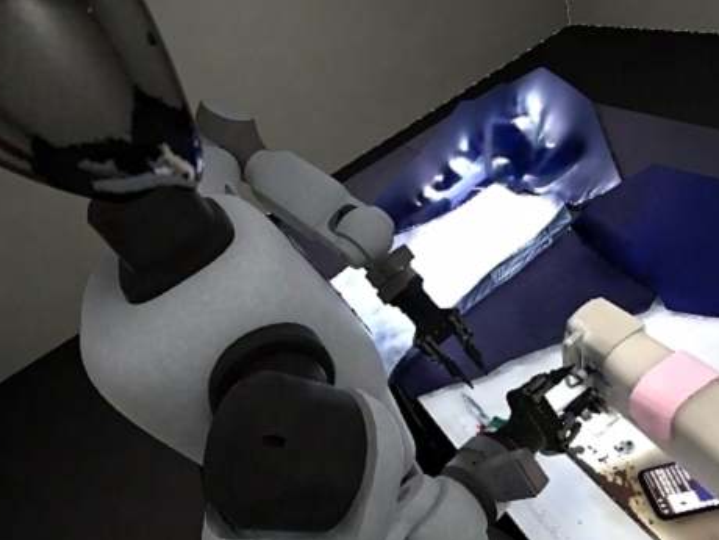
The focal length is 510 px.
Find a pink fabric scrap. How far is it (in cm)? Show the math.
Position in the image: (672, 390)
Edge pixels: (638, 425), (703, 361)
Size in pixels = √((703 - 638)² + (425 - 361)²) = 91 px
Physical size ≈ 10.4 cm
Depth = focal length · physical size / size in pixels = 510 · 10.4 / 91 = 58.3 cm
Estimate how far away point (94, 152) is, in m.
0.355
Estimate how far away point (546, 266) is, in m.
1.139
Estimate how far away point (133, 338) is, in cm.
39.0
